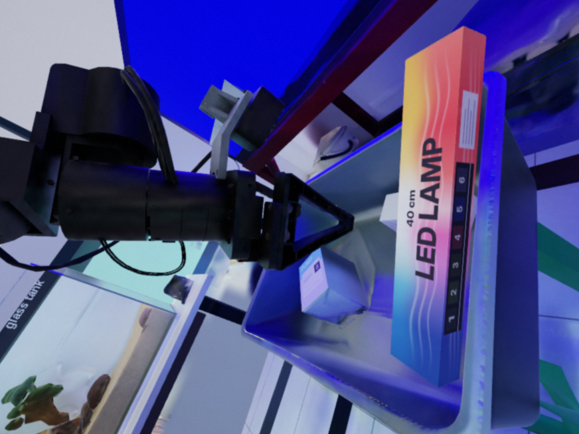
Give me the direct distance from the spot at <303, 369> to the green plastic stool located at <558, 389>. ~45.9 cm.
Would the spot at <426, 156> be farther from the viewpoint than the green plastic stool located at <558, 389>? No.
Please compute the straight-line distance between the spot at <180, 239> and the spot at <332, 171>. ~41.0 cm.
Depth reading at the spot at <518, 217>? ~29.4 cm.
